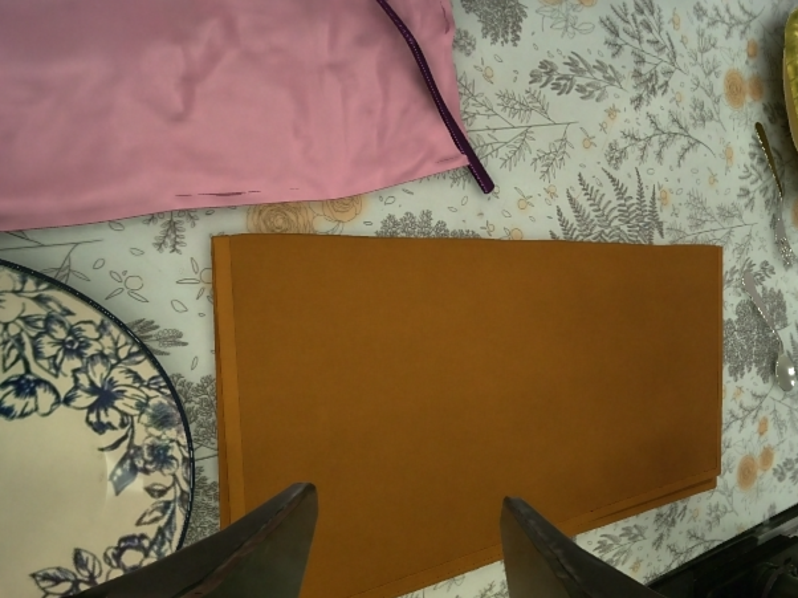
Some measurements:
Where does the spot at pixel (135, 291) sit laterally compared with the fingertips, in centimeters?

For the fingers to line up with the spot at pixel (135, 291), the hand should shift 14.8 cm left.

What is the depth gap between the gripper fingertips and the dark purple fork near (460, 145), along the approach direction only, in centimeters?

The along-axis distance from the fingertips to the dark purple fork near (460, 145) works out to 28.5 cm.

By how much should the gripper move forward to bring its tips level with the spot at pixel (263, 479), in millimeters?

Depth-wise, along the approach, the spot at pixel (263, 479) lies in front of the fingers by 104 mm.

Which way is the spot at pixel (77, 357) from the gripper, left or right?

To center on the spot at pixel (77, 357), the arm must translate left.

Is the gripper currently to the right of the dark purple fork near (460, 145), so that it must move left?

no

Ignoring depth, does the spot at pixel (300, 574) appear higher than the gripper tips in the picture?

No.

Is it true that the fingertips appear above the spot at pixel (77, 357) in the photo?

No.

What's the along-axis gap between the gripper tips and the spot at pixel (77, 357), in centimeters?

Depth-wise, along the approach, the spot at pixel (77, 357) lies in front of the fingers by 10.4 cm.

